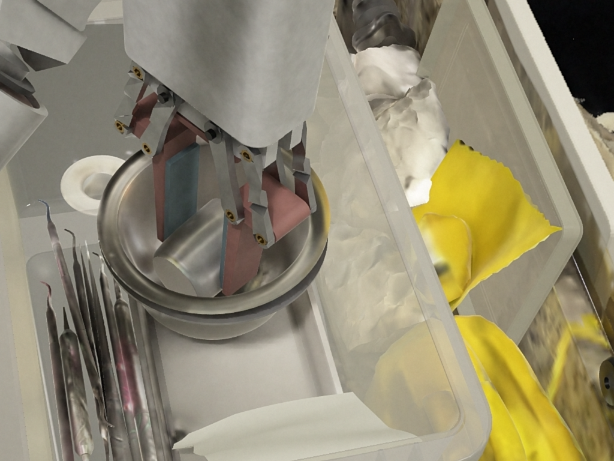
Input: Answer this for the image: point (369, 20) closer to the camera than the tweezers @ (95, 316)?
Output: no
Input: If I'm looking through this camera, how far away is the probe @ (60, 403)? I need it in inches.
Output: around 22.5 inches
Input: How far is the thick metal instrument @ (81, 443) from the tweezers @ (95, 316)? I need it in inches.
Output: around 3.0 inches
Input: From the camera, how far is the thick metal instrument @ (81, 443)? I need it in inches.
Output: around 21.8 inches
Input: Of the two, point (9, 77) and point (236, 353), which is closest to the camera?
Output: point (9, 77)
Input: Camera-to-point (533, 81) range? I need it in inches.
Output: around 25.1 inches
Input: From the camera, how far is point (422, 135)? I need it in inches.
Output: around 27.5 inches
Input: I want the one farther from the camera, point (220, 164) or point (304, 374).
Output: point (304, 374)
